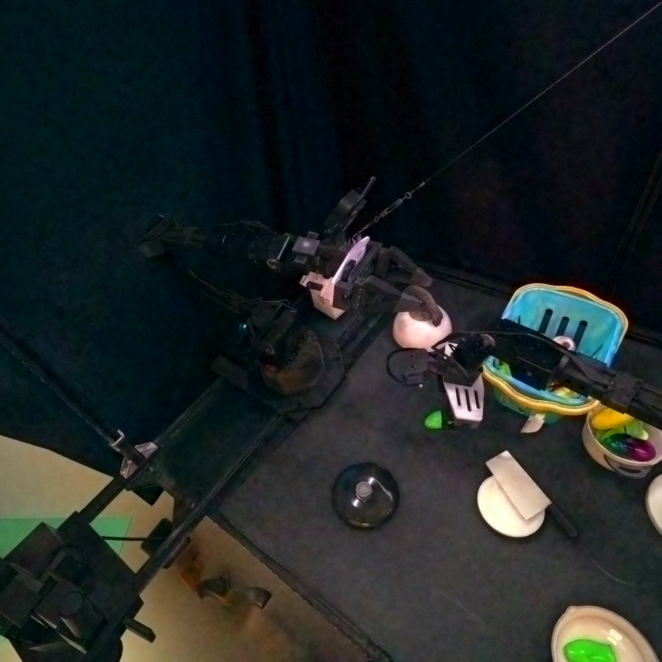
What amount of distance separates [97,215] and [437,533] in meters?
0.700

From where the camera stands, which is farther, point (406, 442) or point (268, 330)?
point (268, 330)

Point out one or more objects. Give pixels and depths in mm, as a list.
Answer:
- white toy cleaver (509, 477): 699 mm
- purple toy eggplant (633, 448): 655 mm
- dark pot lid (357, 504): 705 mm
- teal basket (533, 299): 828 mm

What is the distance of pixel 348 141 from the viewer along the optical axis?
0.953 meters

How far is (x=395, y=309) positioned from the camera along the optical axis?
574 millimetres

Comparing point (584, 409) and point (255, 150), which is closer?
point (584, 409)

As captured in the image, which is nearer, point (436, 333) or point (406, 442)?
point (406, 442)

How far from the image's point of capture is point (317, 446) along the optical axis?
0.804 metres

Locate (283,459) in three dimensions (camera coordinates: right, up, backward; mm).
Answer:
(-88, -239, -796)

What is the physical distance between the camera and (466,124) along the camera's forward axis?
2.611ft

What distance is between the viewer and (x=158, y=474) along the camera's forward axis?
809 millimetres

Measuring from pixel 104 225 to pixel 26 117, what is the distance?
0.545 ft

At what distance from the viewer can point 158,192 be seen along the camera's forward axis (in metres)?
0.780

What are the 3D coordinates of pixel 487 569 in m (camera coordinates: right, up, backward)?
(0.231, -0.351, -0.631)

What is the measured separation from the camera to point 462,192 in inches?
35.25

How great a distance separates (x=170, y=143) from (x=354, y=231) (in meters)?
0.542

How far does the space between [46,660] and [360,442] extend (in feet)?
1.841

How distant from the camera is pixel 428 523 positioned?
0.685 m
